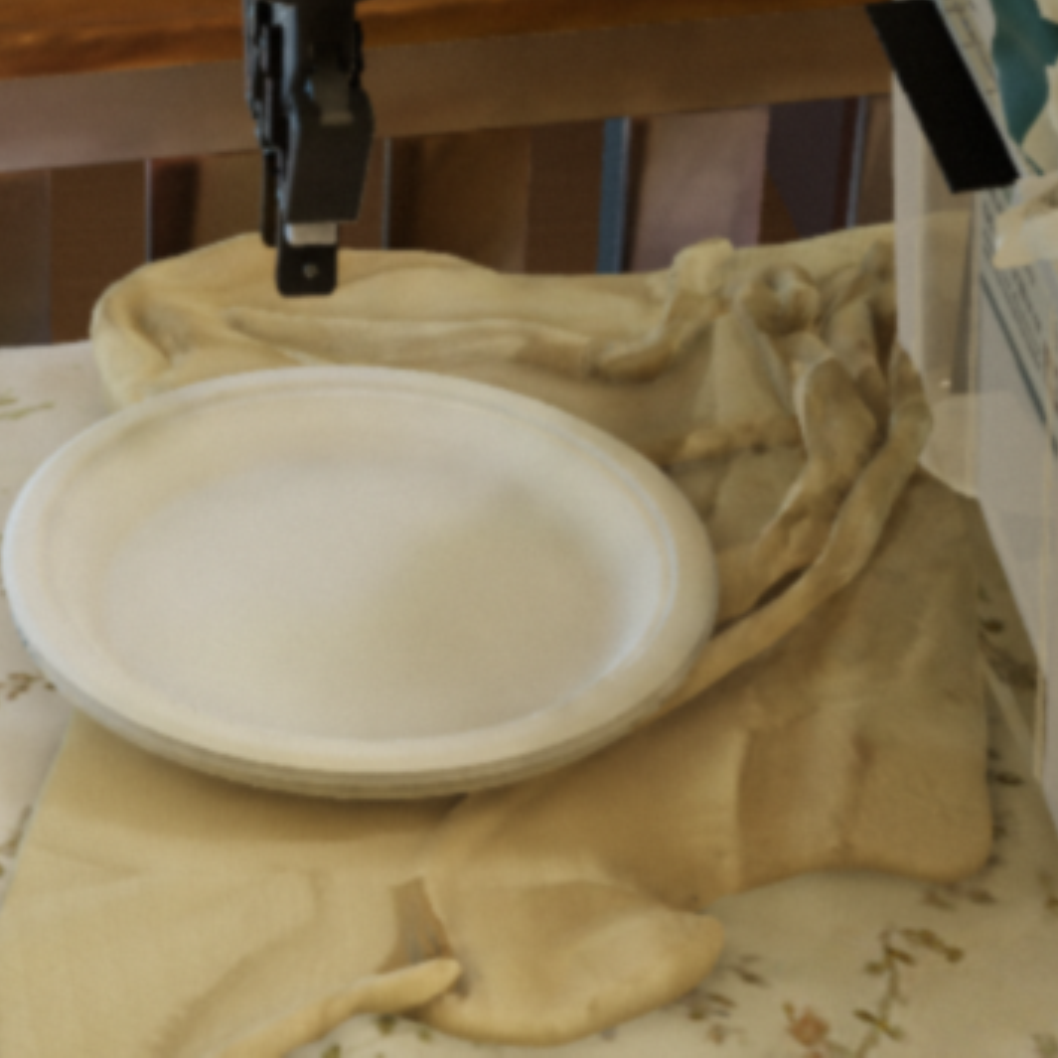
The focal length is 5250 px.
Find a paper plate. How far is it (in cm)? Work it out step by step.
Pixel: (168, 534)
Edge pixels: (2, 569), (711, 569)
Span in the image = 711 − 2 = 709 px
True span ≈ 25.2 cm
Depth = focal length × true span ÷ span in the image = 5250 × 25.2 ÷ 709 = 186.6 cm
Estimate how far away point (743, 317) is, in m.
2.014
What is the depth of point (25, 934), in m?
1.755
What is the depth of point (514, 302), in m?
2.065
